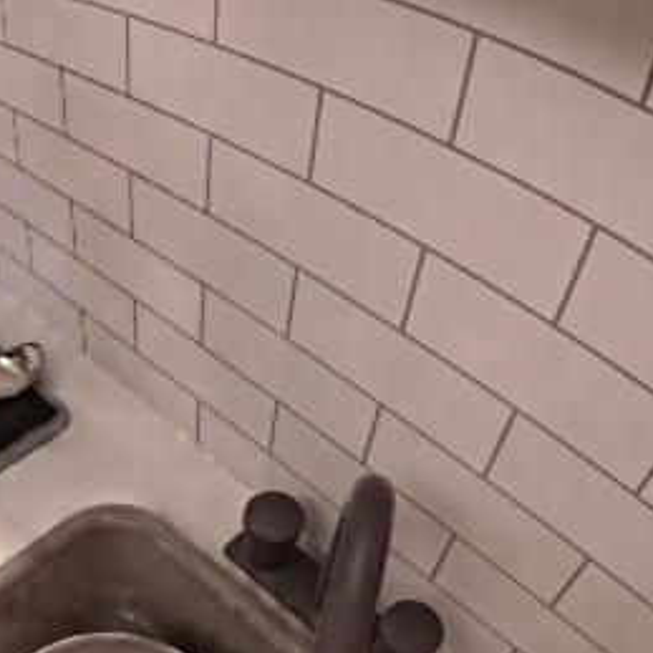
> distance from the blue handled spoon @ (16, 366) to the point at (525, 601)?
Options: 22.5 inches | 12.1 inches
12.1 inches
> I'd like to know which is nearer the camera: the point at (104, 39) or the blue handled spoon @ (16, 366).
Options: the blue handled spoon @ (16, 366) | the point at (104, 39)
the point at (104, 39)
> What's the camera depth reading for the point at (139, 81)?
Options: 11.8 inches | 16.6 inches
11.8 inches
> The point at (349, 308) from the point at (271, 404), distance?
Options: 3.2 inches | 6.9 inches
3.2 inches
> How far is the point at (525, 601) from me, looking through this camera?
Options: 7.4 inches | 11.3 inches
11.3 inches
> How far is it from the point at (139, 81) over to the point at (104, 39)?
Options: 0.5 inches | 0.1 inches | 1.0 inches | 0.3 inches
1.0 inches
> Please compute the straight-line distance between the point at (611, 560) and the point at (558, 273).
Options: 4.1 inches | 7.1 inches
4.1 inches
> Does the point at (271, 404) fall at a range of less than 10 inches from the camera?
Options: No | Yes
No
